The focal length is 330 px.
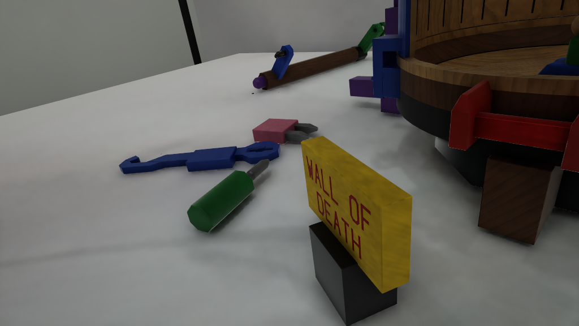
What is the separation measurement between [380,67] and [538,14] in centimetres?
15.3

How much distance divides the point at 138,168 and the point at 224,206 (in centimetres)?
12.1

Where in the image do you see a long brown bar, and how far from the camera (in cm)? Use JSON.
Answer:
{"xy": [332, 60], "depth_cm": 52.5}

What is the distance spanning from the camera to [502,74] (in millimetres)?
129

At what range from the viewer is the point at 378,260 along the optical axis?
0.305ft

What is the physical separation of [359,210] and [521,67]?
0.679 feet

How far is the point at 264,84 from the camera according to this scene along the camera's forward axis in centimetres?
46.2

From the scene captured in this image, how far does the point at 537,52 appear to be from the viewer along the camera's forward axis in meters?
0.246

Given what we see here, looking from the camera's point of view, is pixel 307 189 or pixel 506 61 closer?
pixel 307 189

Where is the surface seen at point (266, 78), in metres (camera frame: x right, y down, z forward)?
(-0.033, -0.118, 0.459)

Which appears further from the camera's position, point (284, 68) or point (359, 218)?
point (284, 68)

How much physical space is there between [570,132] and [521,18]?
0.672 ft

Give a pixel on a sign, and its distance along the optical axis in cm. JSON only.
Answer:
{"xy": [358, 257], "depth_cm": 10.7}

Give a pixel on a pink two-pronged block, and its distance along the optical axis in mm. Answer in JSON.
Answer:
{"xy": [282, 132], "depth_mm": 276}

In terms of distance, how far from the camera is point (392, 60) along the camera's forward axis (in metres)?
0.203

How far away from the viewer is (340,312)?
0.121 meters

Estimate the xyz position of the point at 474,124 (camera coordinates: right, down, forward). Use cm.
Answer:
(7.0, -1.5, 12.4)

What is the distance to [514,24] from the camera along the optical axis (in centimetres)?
25.4

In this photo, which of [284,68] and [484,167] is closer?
[484,167]

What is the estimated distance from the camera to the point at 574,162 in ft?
0.335
